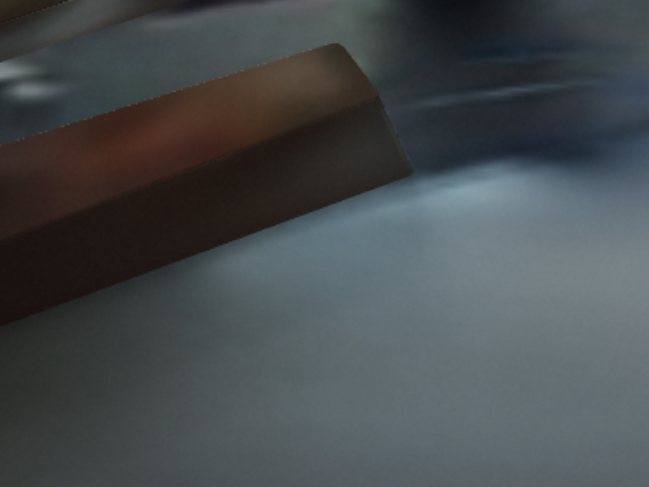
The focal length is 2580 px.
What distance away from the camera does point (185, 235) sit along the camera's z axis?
1309 mm

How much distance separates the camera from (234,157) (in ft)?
4.112

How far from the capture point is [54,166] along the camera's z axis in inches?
49.89

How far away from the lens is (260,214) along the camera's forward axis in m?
1.312

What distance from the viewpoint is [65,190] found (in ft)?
4.141

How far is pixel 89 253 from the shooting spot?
1298 millimetres

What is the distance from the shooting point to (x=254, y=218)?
1313mm

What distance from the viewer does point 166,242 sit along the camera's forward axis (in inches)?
51.59

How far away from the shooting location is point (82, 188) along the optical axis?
1261 millimetres
